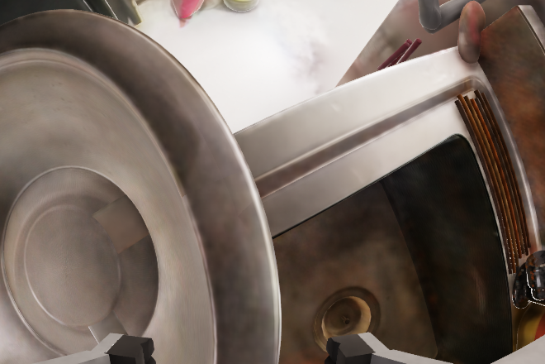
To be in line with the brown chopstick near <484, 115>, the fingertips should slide 10 inches right.
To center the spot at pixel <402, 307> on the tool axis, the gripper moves 11 inches right and 4 inches down.
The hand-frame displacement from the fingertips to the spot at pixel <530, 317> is 13 inches right, 3 inches down and 4 inches forward.
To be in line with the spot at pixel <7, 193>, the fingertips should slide 8 inches left.
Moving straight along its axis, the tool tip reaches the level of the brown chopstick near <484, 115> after 4 inches.
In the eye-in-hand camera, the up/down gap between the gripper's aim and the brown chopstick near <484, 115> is 6 inches up.
